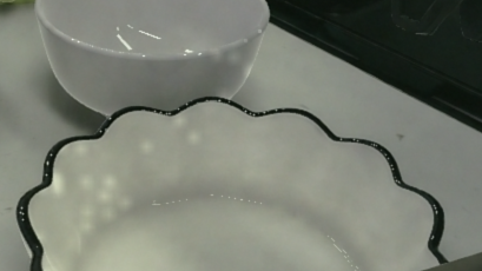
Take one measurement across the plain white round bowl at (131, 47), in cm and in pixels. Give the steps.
Actual size ≈ 10.3 cm
Edge pixels: (44, 46), (268, 22)
Size in pixels = sqrt((268 - 44)^2 + (46 - 22)^2) = 225 px
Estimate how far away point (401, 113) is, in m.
0.399
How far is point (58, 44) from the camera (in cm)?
34.0
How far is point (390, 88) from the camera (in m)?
0.420
